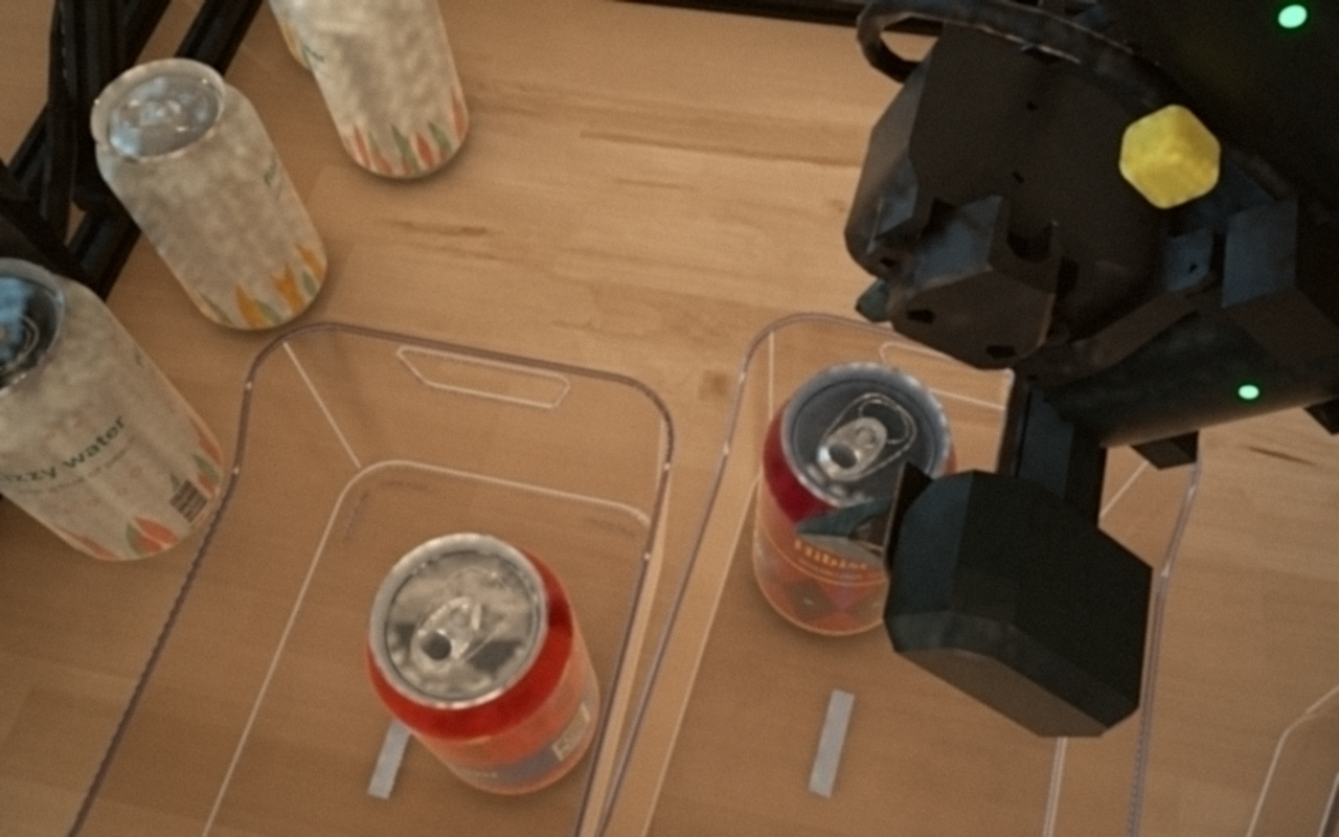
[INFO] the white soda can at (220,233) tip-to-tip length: 125 mm
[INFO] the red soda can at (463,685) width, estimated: 63 mm
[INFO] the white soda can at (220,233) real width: 65 mm
